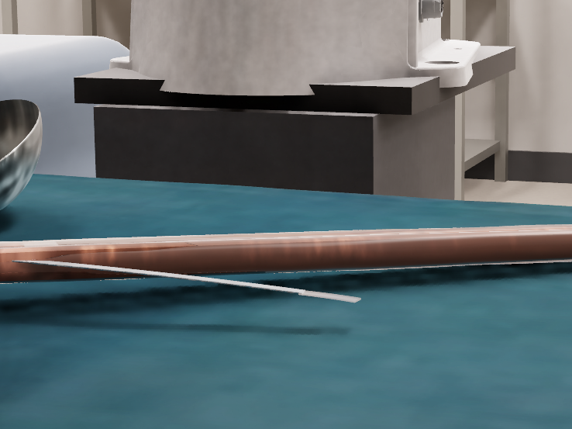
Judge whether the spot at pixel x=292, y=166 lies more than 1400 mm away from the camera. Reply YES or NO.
NO
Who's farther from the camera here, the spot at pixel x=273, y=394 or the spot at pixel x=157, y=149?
The spot at pixel x=157, y=149
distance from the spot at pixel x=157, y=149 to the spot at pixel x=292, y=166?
Approximately 68 mm
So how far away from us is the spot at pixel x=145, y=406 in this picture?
Approximately 335 mm
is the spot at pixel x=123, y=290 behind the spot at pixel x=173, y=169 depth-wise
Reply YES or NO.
NO
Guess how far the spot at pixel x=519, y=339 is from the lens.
Approximately 380 mm
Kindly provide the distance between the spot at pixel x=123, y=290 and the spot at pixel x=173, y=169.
Approximately 377 mm
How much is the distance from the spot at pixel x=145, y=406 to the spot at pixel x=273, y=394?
Approximately 26 mm
